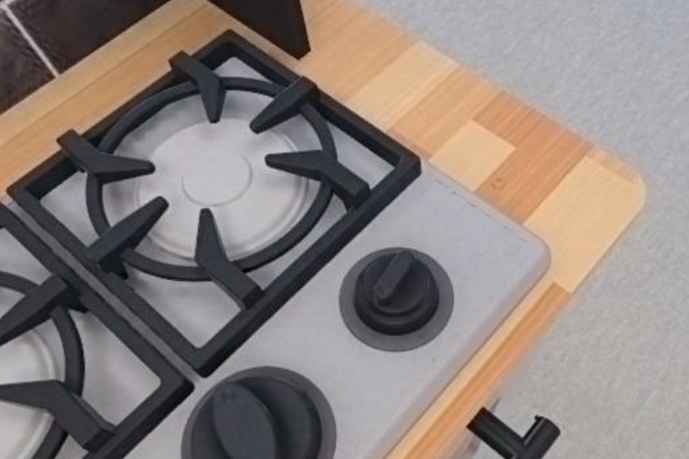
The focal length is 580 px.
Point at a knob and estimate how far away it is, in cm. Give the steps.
Location: (283, 431)
Edge pixels: (191, 440), (320, 440)
Apparent size = 320 - 191 = 129 px
Real size: about 4.6 cm
Distance = focal length * real size / apparent size = 580 * 4.6 / 129 = 20.7 cm
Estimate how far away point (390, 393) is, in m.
0.226
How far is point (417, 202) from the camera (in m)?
0.264
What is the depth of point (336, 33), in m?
0.325
